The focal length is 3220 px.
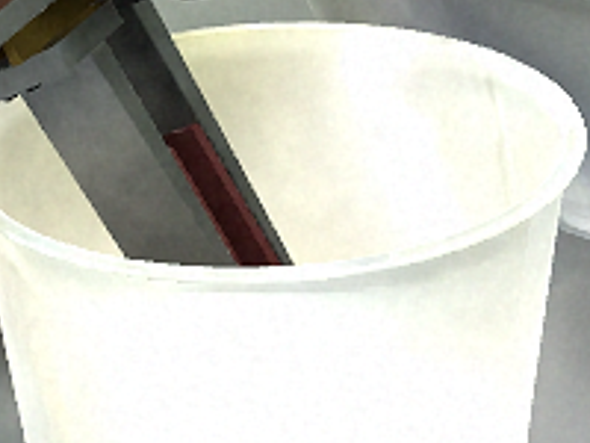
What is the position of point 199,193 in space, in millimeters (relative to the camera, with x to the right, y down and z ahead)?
(-21, -6, 703)

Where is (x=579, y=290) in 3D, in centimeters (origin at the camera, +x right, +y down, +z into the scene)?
(7.4, 1.8, 85.3)

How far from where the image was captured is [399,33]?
774 mm

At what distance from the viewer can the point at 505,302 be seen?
0.69 metres

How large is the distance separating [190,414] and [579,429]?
0.14m

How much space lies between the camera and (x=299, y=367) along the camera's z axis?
2.209ft

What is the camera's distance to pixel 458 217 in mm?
775

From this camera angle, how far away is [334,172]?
2.592 feet

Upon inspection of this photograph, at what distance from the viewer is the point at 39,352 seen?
2.302 ft

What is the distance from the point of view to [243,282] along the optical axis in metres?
0.66

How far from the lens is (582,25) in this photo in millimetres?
790

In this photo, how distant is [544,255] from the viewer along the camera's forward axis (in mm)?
706

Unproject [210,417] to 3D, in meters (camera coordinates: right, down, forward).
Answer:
(-0.018, 0.041, 0.682)
